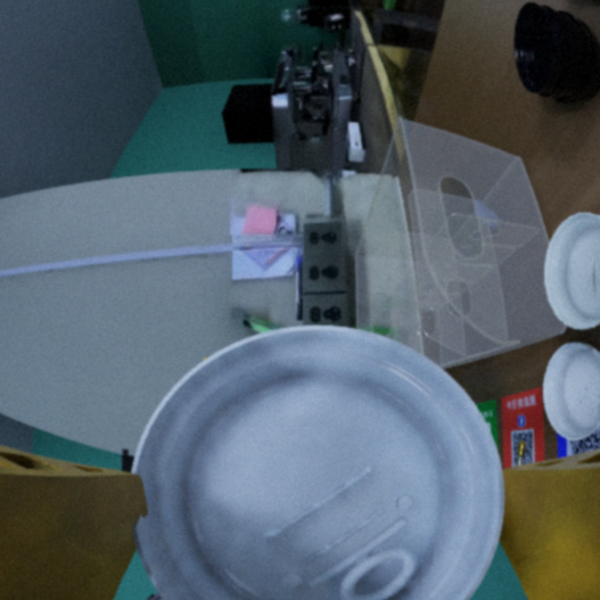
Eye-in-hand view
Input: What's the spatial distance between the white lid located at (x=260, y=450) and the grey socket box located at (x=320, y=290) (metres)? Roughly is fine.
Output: 0.56m
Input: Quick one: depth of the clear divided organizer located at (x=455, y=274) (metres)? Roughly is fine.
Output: 0.23m
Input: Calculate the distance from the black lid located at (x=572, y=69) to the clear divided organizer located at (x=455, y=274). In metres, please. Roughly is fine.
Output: 0.19m
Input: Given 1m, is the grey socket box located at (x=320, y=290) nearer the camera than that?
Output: Yes
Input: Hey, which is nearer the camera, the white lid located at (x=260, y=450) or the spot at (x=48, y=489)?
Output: The spot at (x=48, y=489)
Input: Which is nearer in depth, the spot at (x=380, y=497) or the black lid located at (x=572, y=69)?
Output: The spot at (x=380, y=497)
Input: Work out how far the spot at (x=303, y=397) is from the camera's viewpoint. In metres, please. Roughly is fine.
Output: 0.08m
